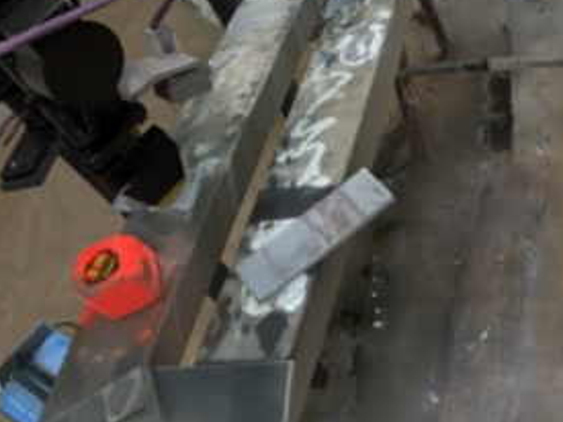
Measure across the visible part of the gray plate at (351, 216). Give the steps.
True size ≈ 12.1 cm
Edge pixels: (248, 286), (380, 183)
Size in the image = √((380 - 248)² + (286 - 183)²) = 167 px
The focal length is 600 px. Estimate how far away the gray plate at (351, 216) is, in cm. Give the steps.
Depth = focal length × true size / size in the image = 600 × 12.1 / 167 = 43.5 cm
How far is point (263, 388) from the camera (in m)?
0.38
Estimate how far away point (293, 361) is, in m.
0.38
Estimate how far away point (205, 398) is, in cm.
39.5
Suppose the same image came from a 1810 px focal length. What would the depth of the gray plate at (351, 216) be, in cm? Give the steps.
Depth = focal length × true size / size in the image = 1810 × 12.1 / 167 = 131.1 cm
